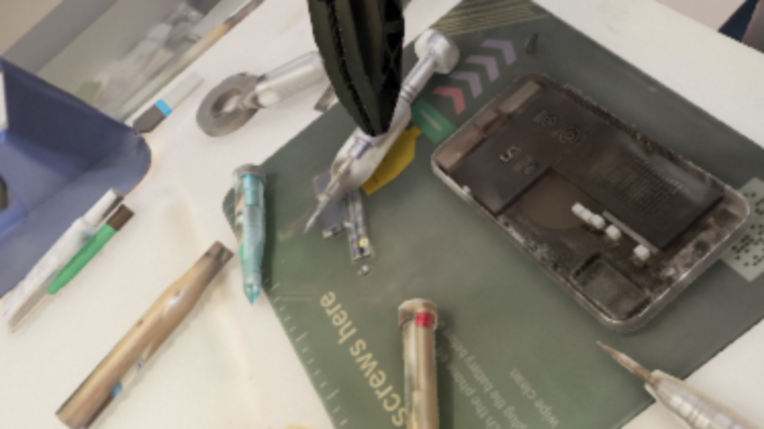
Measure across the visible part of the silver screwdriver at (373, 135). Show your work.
Real size ≈ 12.2 cm
Endpoints: (306, 225), (447, 37)
Size in the image = √((447 - 306)² + (225 - 37)²) = 235 px
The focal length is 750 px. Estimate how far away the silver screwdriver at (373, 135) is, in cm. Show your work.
Distance from the camera = focal length × real size / size in the image = 750 × 12.2 / 235 = 38.9 cm
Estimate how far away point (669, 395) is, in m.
0.249
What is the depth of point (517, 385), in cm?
28.7
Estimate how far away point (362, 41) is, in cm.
27.5
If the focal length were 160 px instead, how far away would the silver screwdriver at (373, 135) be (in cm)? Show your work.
Distance from the camera = focal length × real size / size in the image = 160 × 12.2 / 235 = 8.3 cm
